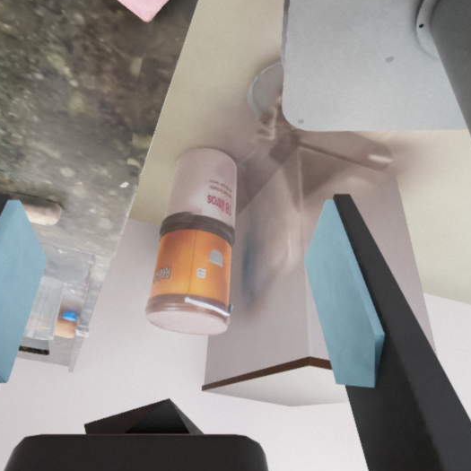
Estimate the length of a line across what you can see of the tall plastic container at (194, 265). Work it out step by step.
Real span ≈ 26.3 cm
Edges: (157, 258), (230, 272)
Span in the image = √((230 - 157)² + (272 - 258)²) = 74 px
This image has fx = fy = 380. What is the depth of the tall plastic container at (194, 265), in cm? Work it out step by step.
Depth = focal length × real span / span in the image = 380 × 26.3 / 74 = 135.1 cm
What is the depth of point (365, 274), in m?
0.084
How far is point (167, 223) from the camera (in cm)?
138.0
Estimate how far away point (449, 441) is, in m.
0.061
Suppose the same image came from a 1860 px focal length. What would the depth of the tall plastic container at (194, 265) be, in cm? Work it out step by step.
Depth = focal length × real span / span in the image = 1860 × 26.3 / 74 = 661.1 cm
